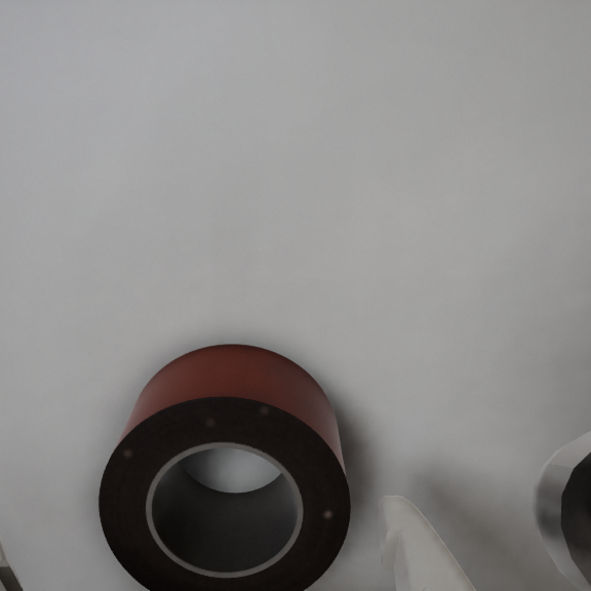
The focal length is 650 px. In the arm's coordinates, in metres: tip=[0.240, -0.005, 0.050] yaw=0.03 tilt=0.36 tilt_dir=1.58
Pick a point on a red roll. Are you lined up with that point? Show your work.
Red roll: at (292, 414)
Spot straight below the gripper: (284, 426)
Offset right in the image ≈ 0.001 m
Offset up in the image ≈ 0.016 m
Image right, in the arm's axes = (cos(yaw), sin(yaw)) = (cos(0.03), sin(0.03)) = (1.000, 0.030)
Image up, in the arm's axes = (-sin(yaw), cos(yaw)) = (-0.030, 1.000)
Move = offset right × image right + offset up × image up = 0.001 × (1.000, 0.030) + 0.016 × (-0.030, 1.000) = (0.001, 0.016) m
Goal = tip + move = (0.240, -0.005) + (0.001, 0.016) = (0.241, 0.011) m
Distance to move = √(0.001² + 0.016²) = 0.016 m
Lined up (within 0.02 m)? 0.016 < 0.02, so yes
